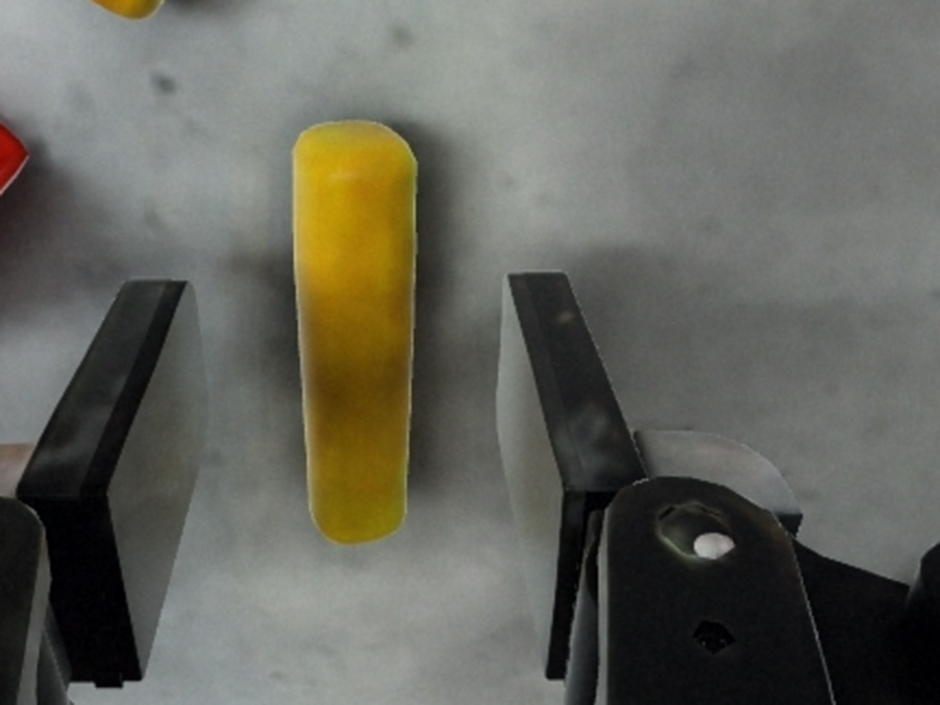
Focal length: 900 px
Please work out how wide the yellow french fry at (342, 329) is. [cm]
1.4 cm.

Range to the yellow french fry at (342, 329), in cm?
10.3 cm.

